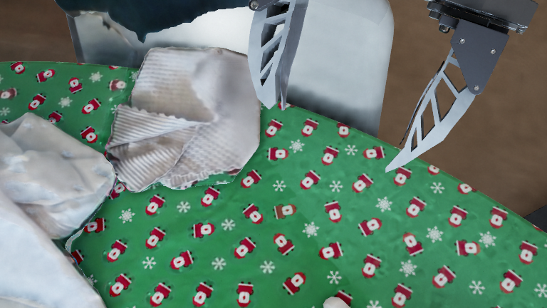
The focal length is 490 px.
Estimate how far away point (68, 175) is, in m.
0.476
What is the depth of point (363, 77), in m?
0.498
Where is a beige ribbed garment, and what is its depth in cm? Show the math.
Pixel: (176, 105)
Edges: (113, 119), (259, 119)
Span in pixels = 259 - 113 = 146 px
Actual span ≈ 15.7 cm
Distance = focal length · actual span / span in pixels = 490 · 15.7 / 146 = 52.7 cm
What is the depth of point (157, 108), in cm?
52.9
